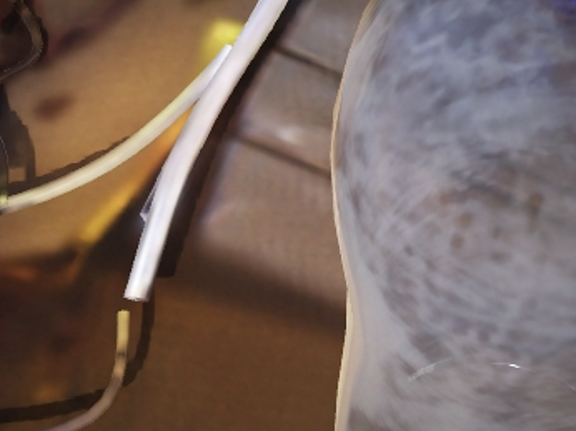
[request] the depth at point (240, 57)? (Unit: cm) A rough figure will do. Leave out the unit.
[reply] 55
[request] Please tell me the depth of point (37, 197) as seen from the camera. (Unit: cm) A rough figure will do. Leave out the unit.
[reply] 55
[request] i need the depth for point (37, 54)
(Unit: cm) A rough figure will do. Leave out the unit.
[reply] 59
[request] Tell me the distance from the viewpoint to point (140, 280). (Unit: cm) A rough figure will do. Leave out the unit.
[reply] 53
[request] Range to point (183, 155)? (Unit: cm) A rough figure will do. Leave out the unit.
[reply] 54
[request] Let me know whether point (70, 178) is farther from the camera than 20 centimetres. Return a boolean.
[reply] True
